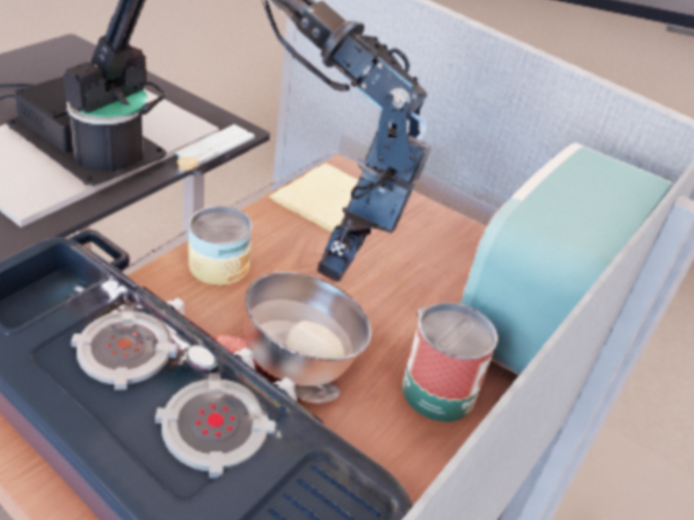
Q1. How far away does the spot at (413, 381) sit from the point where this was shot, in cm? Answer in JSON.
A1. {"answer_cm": 63.7}

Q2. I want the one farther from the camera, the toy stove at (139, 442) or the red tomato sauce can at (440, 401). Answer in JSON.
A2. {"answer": "red tomato sauce can"}

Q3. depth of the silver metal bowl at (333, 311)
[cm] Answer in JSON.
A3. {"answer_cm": 69.7}

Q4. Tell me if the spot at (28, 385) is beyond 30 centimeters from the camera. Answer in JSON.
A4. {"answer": true}

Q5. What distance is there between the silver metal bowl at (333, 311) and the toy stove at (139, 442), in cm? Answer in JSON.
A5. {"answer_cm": 23.5}

